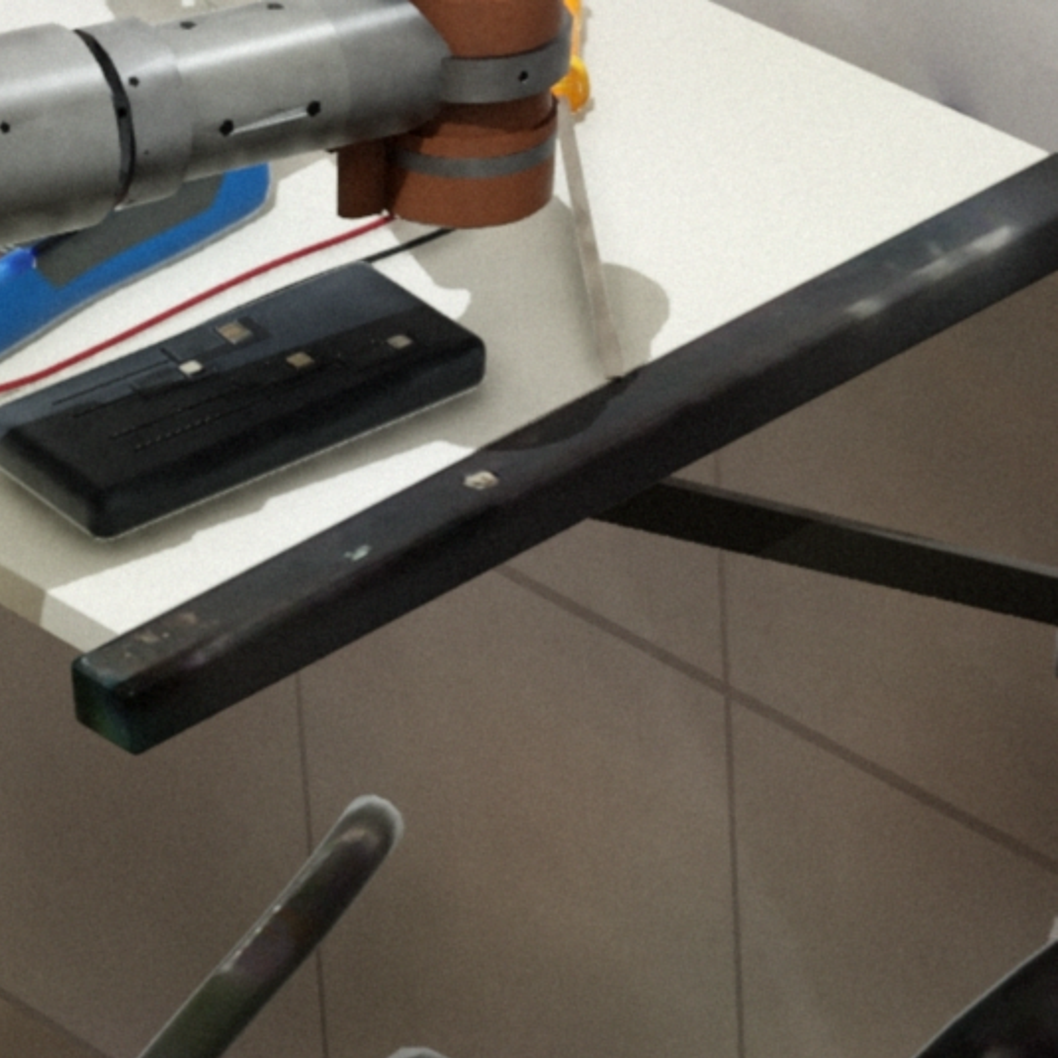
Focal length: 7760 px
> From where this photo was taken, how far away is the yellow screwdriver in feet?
It's roughly 8.1 feet from the lens.
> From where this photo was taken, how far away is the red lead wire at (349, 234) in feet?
It's roughly 7.9 feet from the lens.
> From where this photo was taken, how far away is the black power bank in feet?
It's roughly 7.6 feet from the lens.
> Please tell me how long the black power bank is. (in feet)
Around 0.5 feet, longest side.
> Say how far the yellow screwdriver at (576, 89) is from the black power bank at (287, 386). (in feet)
Looks like 0.7 feet.
